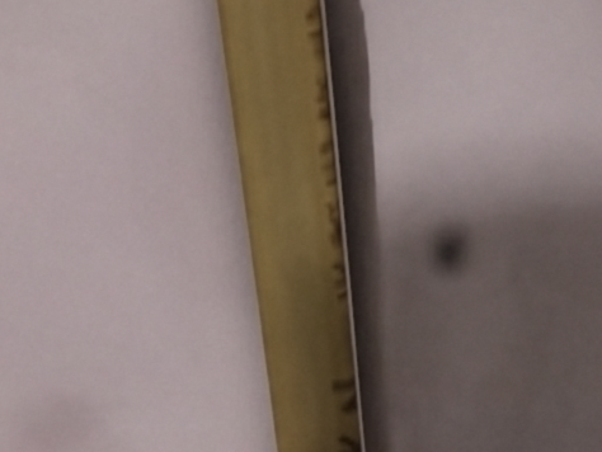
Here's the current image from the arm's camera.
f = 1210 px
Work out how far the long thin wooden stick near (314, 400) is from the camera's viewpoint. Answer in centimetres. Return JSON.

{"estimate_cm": 9.5}

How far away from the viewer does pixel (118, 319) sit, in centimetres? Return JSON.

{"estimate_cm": 10.0}

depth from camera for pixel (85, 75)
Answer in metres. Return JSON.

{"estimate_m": 0.090}

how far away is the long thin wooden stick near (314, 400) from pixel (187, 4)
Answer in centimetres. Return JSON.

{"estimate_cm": 3.2}

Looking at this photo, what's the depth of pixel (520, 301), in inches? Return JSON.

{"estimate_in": 3.8}

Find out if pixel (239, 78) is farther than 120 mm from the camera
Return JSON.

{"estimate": false}

